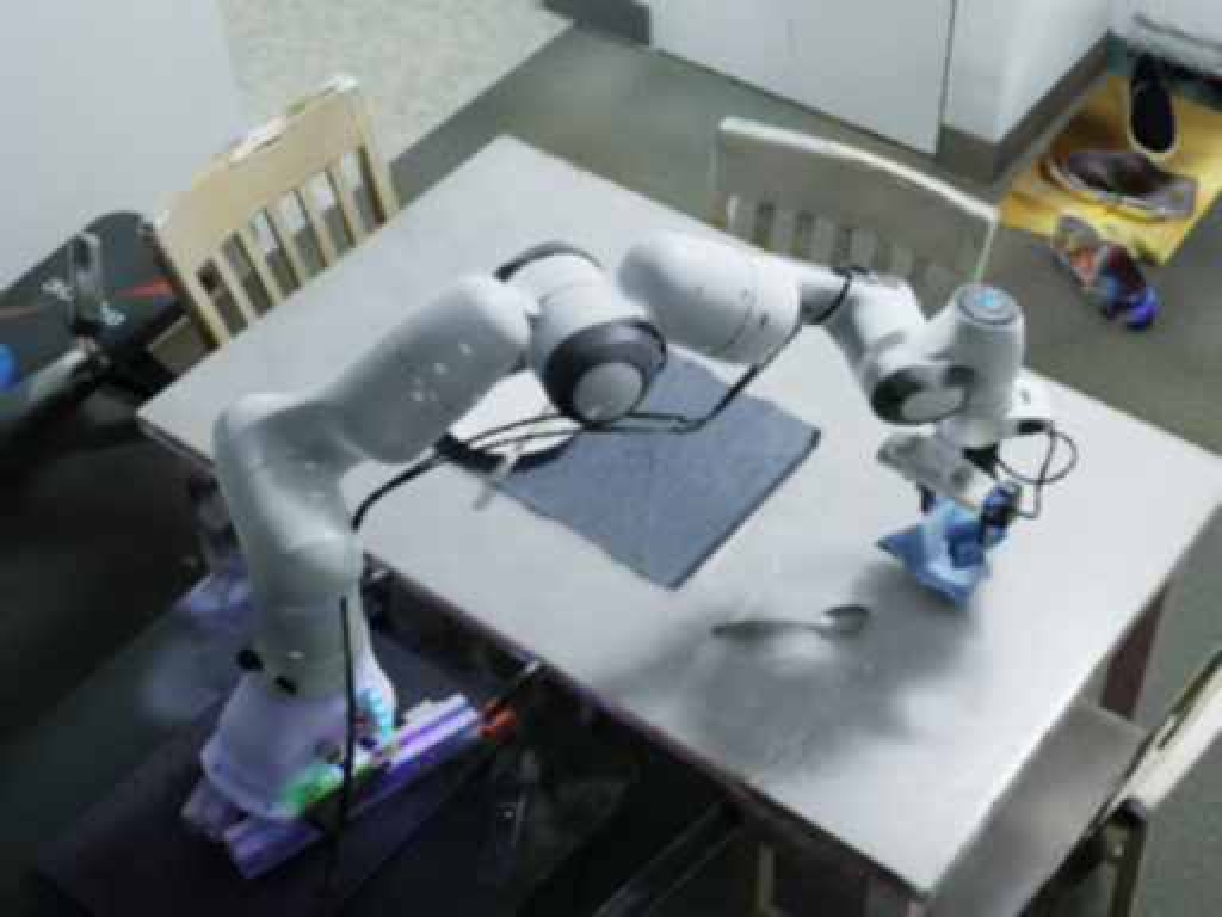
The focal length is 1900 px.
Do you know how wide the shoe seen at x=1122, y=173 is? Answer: 11 centimetres
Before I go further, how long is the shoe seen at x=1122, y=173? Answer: 28 centimetres
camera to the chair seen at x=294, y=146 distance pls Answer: 274 centimetres
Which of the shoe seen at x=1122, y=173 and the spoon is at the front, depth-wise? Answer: the spoon
